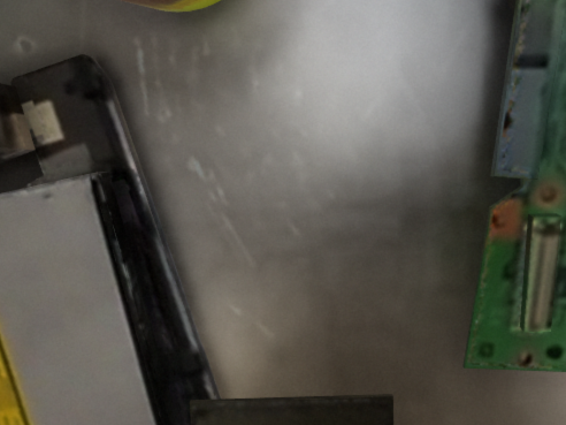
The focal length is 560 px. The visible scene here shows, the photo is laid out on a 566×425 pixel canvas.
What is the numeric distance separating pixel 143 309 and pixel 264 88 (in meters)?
0.07

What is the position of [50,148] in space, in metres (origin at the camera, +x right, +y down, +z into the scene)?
(-0.066, -0.018, 0.161)

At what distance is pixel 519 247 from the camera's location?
123mm

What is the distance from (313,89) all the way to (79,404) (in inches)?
4.33

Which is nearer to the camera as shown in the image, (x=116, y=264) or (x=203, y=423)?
(x=203, y=423)

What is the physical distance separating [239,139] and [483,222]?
70 mm

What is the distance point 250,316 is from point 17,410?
71 millimetres

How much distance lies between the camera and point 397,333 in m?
0.16

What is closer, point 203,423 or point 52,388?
point 203,423

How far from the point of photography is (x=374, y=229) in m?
0.16

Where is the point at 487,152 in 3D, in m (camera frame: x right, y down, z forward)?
(0.054, -0.016, 0.148)

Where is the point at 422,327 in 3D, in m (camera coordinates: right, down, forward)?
(0.040, 0.033, 0.158)

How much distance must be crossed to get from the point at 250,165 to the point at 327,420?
0.273 feet

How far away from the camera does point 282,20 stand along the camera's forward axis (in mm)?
151

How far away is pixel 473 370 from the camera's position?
158 mm

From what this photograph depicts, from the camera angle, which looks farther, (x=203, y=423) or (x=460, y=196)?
(x=460, y=196)

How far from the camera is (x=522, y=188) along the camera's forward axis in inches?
4.72

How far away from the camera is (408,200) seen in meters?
0.15

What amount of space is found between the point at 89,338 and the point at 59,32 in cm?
8.6

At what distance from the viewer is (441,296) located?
15.6 centimetres

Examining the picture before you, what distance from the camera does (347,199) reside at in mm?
156
